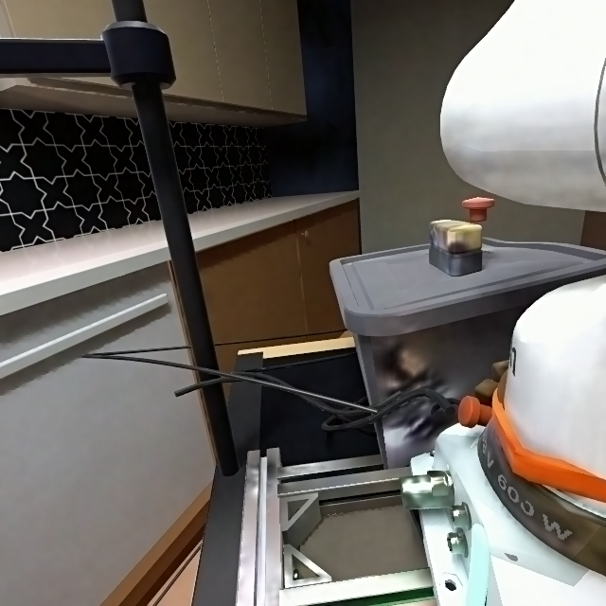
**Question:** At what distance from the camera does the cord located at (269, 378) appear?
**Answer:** About 37.0 cm.

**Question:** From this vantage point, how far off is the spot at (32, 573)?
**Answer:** About 76.0 cm.

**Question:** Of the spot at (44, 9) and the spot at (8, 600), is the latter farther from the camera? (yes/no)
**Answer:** No.

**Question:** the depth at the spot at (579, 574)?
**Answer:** About 19.9 cm.

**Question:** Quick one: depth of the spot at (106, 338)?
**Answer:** About 86.3 cm.

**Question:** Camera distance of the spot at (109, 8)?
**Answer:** About 109.1 cm.

